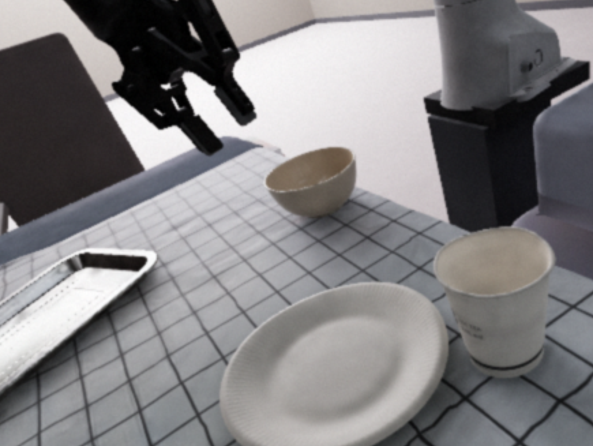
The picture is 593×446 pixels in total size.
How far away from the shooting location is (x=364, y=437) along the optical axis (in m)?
0.285

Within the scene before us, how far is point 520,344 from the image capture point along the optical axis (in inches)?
10.73

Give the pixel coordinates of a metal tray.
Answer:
(21, 333)

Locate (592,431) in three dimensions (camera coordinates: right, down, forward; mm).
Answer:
(175, 123, 237)

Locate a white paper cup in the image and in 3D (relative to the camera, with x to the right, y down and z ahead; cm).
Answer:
(502, 330), at (13.0, 6.7, 26.7)

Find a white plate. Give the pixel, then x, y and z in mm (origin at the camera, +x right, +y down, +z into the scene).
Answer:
(368,345), at (64, 100, 366)

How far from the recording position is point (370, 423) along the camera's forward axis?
296mm

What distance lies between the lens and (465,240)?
1.023 feet

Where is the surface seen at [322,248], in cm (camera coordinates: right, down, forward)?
(4.0, 3.3, 53.3)

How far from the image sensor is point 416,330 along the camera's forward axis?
35.4cm

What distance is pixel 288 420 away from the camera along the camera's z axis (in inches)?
13.25

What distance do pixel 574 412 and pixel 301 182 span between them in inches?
18.06

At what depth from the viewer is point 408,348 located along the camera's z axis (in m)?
0.349

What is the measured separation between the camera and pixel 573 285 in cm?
33.9

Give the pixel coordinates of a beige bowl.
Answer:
(316, 177)
